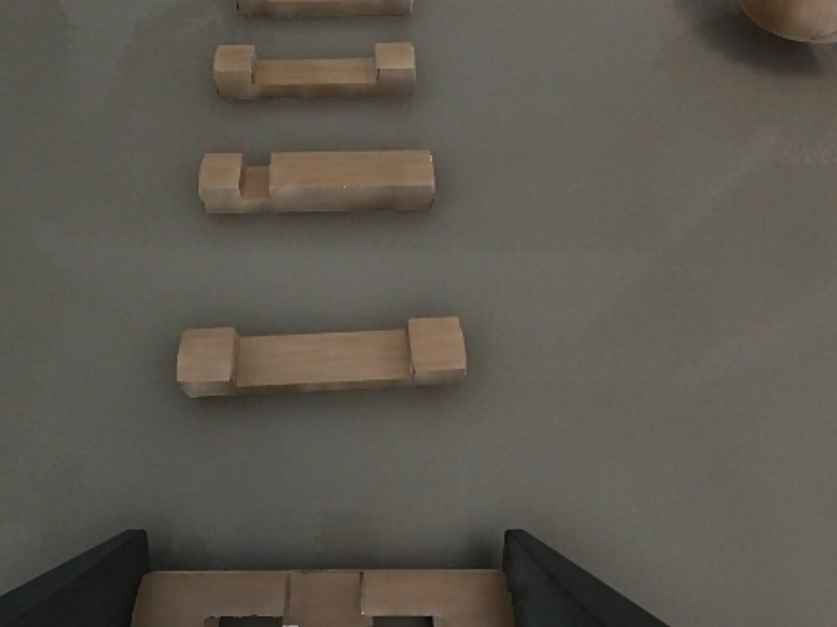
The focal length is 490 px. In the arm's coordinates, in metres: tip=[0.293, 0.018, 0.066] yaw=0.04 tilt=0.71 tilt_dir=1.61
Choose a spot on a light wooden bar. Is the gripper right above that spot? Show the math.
Light wooden bar: pixel (357, 188)
Where the gripper would land: (329, 562)
Error right in the picture ~ 0.005 m
Error up in the picture ~ 0.079 m
Picture right, in the arm's axes = (cos(yaw), sin(yaw)) = (cos(0.04), sin(0.04)) = (0.999, 0.040)
Picture up, in the arm's axes = (-sin(yaw), cos(yaw)) = (-0.040, 0.999)
Move = error right * picture right + error up * picture up = 0.005 * (0.999, 0.040) + 0.079 * (-0.040, 0.999) = (0.002, 0.079) m
New position = tip + move = (0.293, 0.018) + (0.002, 0.079) = (0.295, 0.097) m
Distance to move = sqrt(0.002**2 + 0.079**2) = 0.079 m
Lined up (within 0.02 m)? 0.079 >= 0.02, so no
